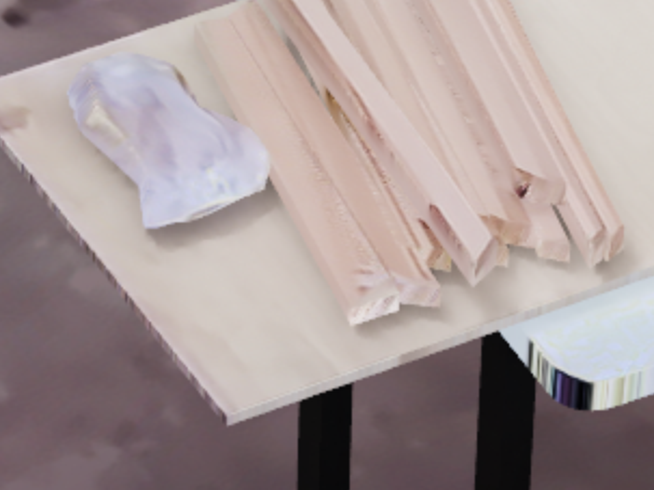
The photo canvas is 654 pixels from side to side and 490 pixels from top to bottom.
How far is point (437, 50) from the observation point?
4001mm

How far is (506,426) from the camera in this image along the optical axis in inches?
159.69

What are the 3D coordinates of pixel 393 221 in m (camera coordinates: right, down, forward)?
(0.040, -0.014, 3.884)

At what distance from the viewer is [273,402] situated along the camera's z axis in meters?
3.789

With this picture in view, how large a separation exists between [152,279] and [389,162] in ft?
0.541

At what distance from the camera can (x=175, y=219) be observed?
3887 millimetres

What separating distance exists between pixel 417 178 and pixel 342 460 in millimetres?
455

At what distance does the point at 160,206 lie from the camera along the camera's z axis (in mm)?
3891

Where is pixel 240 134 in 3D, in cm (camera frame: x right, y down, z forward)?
(-5.2, -6.7, 393.2)

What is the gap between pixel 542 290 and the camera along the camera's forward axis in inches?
152.14

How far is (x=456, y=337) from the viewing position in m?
3.834

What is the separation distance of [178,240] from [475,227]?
0.182m

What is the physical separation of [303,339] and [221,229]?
10.9 cm

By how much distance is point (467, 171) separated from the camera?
3916 millimetres
